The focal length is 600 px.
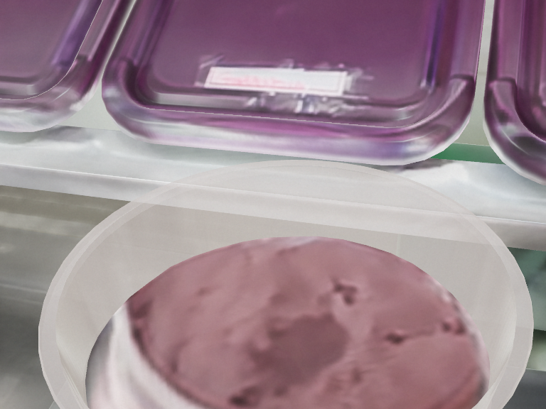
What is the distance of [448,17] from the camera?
0.704 ft

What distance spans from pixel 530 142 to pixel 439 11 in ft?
0.21

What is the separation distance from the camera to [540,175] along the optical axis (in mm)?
180

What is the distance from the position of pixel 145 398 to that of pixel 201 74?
142mm

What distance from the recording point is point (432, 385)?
0.11 m

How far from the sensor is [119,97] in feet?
0.72

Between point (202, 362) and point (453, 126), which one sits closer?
point (202, 362)

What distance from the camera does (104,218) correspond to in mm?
517

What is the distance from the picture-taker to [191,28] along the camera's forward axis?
23.2cm

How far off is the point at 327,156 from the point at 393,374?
0.341 feet

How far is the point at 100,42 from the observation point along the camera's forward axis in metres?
0.24

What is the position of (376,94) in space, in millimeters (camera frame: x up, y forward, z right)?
(37, 202, 35)

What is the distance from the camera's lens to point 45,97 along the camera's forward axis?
8.90 inches

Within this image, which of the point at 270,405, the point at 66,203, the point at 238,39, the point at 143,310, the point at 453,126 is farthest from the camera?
the point at 66,203

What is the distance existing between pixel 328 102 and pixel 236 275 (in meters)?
0.09

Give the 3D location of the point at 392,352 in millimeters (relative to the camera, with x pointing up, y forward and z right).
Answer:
(-28, 112, 22)

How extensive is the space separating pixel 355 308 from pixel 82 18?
18.7 centimetres

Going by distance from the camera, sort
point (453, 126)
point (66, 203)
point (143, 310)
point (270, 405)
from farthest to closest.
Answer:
point (66, 203)
point (453, 126)
point (143, 310)
point (270, 405)

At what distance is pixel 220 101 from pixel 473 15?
93 millimetres

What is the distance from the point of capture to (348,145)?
0.631 ft

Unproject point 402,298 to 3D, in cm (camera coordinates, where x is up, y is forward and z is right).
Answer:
(-2.0, 12.4, 2.7)

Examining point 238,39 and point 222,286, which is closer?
point 222,286

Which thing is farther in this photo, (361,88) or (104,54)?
(104,54)
